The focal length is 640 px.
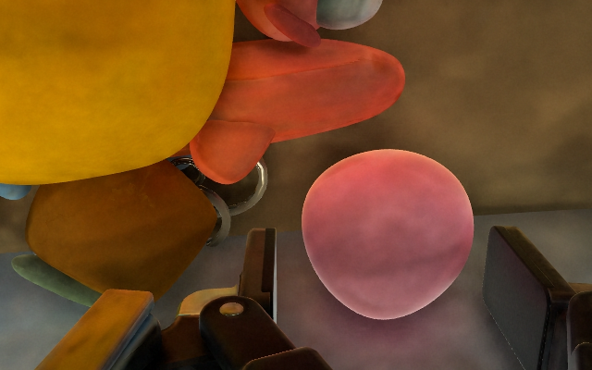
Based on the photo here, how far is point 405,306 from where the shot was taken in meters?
0.15

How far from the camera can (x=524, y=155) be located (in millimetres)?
187

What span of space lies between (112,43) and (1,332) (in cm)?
10.7

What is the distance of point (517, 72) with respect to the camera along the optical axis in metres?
0.17

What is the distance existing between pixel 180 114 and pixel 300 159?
0.246 feet

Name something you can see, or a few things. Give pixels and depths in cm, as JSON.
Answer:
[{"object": "pink ball shaped toy", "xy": [364, 214], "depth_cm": 14.2}, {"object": "grey ring", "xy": [255, 194], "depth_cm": 18.0}]

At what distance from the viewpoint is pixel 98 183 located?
14.2cm

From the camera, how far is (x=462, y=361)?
155 mm

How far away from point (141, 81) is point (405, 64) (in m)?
0.09

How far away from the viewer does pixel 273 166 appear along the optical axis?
17.9 cm

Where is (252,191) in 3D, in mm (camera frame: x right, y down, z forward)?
(-13, 2, 184)

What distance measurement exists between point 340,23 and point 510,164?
94mm

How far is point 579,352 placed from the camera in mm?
98

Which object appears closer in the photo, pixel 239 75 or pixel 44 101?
pixel 44 101

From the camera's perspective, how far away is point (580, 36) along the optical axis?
0.524ft

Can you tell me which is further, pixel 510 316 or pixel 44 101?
pixel 510 316

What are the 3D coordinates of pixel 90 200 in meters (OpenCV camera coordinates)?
(-0.045, 0.003, 0.141)

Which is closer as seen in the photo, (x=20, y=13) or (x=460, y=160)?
(x=20, y=13)
